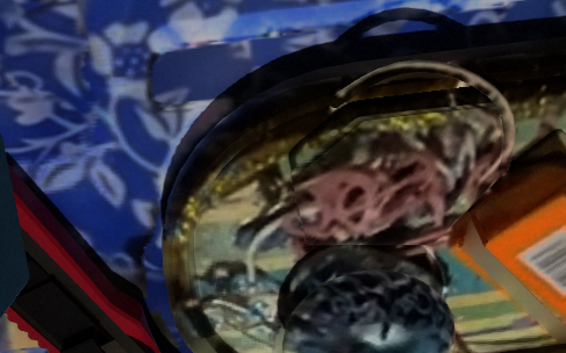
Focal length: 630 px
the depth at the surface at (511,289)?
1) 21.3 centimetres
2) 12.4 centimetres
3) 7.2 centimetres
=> 1
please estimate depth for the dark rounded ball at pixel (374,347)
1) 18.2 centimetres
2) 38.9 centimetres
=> 1
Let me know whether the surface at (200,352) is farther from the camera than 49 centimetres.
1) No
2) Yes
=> 1
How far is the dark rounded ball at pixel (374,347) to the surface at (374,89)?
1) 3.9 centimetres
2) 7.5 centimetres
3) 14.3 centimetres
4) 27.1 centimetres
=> 2
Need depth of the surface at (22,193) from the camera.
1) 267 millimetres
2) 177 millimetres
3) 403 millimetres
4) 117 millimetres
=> 2
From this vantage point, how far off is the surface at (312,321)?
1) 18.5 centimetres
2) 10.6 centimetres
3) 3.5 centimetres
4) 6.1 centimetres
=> 1
